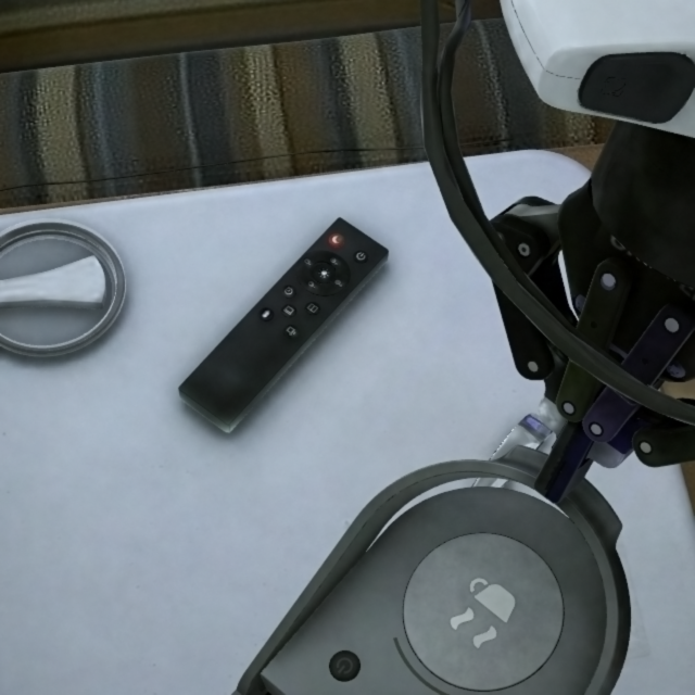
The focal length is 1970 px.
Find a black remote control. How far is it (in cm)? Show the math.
Position in the image: (232, 359)
Opposite edges: (259, 300), (308, 346)
Size in pixels = sqrt((308 - 259)**2 + (346 - 300)**2) = 67 px
Actual size ~ 4.0 cm
Distance = focal length * actual size / size in pixels = 1970 * 4.0 / 67 = 117.6 cm
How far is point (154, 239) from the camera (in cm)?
119.3
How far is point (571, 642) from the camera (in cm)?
74.0
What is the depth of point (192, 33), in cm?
157.0
